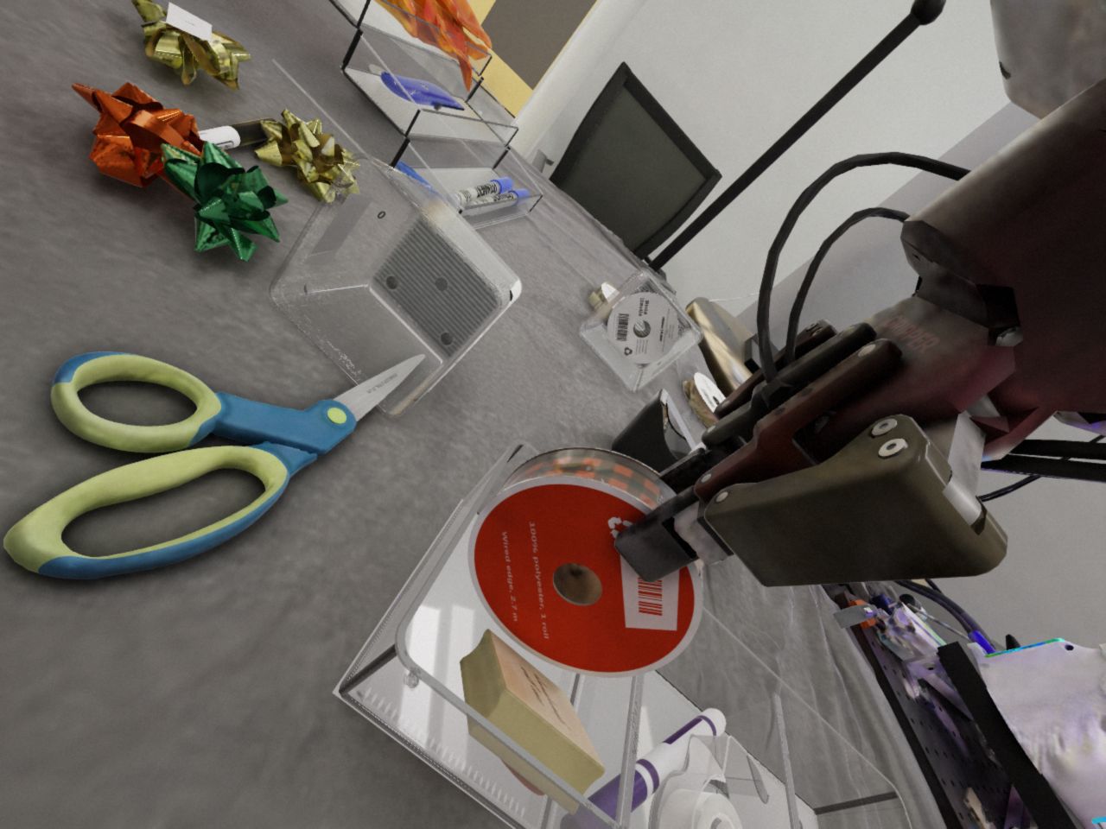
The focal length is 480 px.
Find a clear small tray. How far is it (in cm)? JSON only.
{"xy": [385, 227], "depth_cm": 29.1}
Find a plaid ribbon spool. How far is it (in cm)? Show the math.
Position in the image: (569, 574)
Opposite edges: (540, 453), (629, 676)
Span in pixels = √((629 - 540)² + (676 - 453)²) = 240 px
True span ≈ 10.2 cm
Depth = focal length × true span / span in pixels = 480 × 10.2 / 240 = 20.4 cm
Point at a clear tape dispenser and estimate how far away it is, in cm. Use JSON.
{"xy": [719, 753], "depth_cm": 24.3}
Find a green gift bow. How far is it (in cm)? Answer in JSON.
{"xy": [219, 187], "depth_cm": 24.1}
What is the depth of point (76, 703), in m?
0.135
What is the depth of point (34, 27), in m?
0.265
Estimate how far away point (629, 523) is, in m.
0.179
